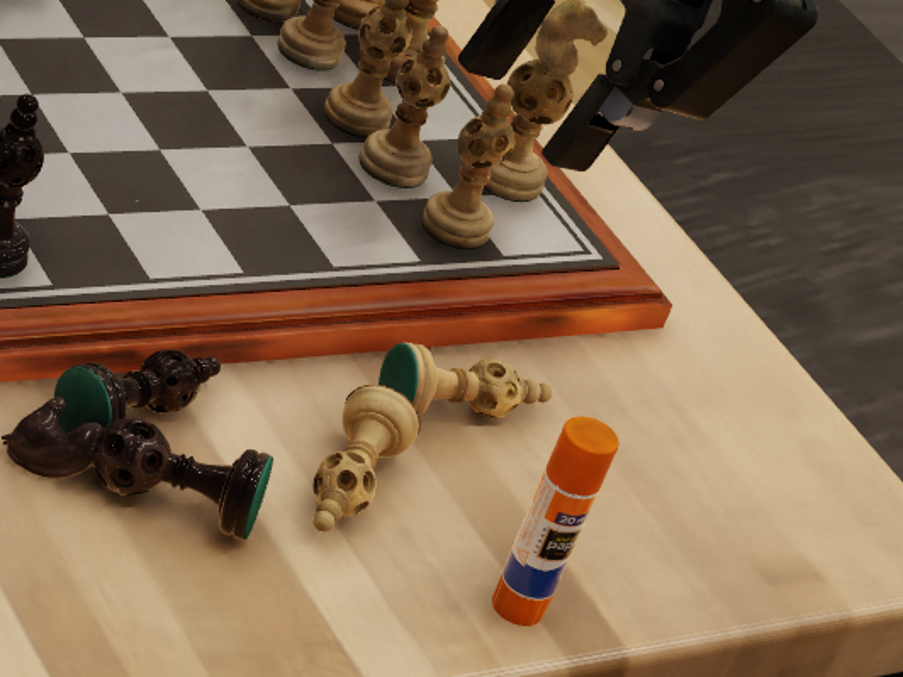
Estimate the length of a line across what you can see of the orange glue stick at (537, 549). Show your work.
Actual size ≈ 2.0 cm
Endpoints: (514, 539), (566, 562)
Apparent size = √((566 − 514)² + (562 − 539)²) = 57 px
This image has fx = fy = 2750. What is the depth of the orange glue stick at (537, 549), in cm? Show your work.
Depth = focal length × actual size ÷ apparent size = 2750 × 2.0 ÷ 57 = 96.5 cm
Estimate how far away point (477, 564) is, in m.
0.98
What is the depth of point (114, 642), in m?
0.89
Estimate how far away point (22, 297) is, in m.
0.98
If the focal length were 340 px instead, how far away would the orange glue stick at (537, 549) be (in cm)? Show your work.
Depth = focal length × actual size ÷ apparent size = 340 × 2.0 ÷ 57 = 11.9 cm
